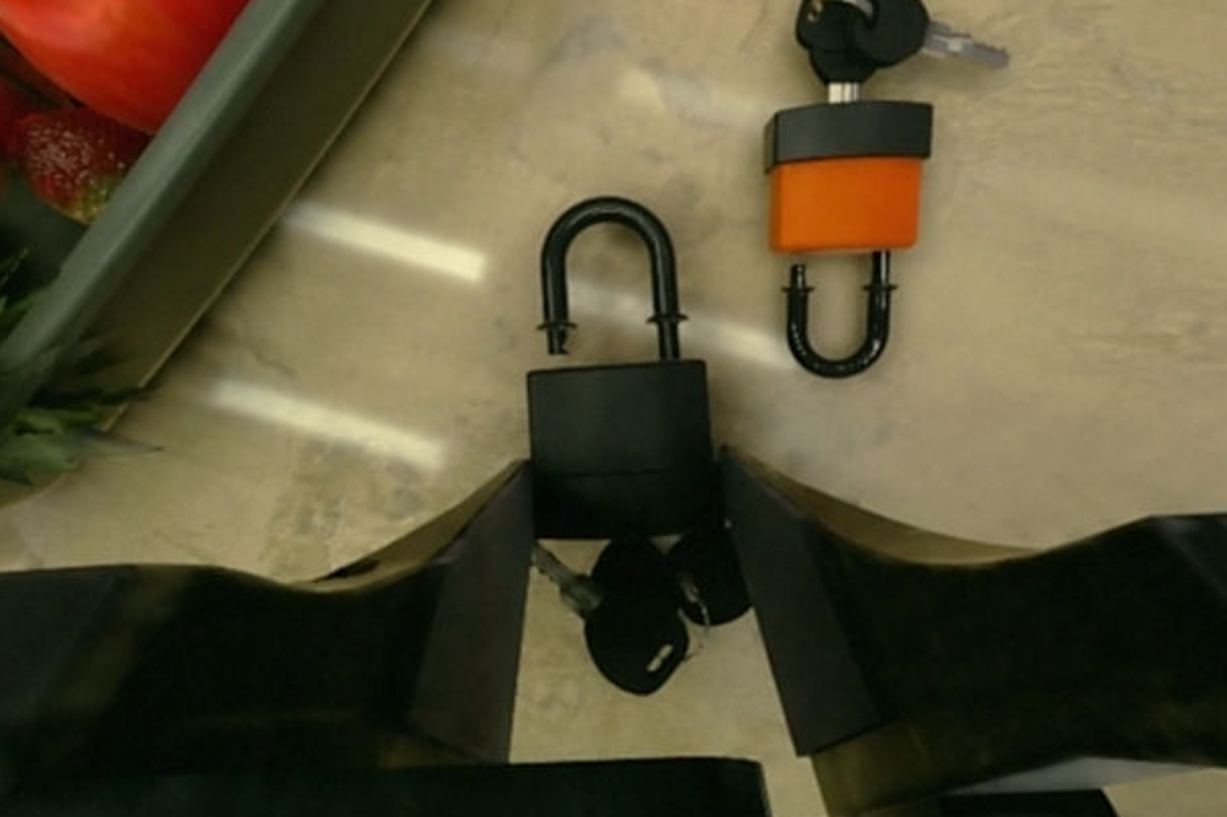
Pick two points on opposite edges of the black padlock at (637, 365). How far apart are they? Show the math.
True size ~ 5.2 cm
Endpoints: (526, 375), (704, 359)
Apparent size = sqrt((704 - 526)**2 + (375 - 359)**2) = 179 px
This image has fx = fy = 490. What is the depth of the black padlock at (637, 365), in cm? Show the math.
Distance from the camera = focal length * true size / apparent size = 490 * 5.2 / 179 = 14.2 cm
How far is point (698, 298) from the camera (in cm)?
17.1
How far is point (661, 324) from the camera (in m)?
0.15
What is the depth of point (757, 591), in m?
0.12
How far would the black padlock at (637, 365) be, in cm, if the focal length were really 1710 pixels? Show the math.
Distance from the camera = focal length * true size / apparent size = 1710 * 5.2 / 179 = 49.7 cm
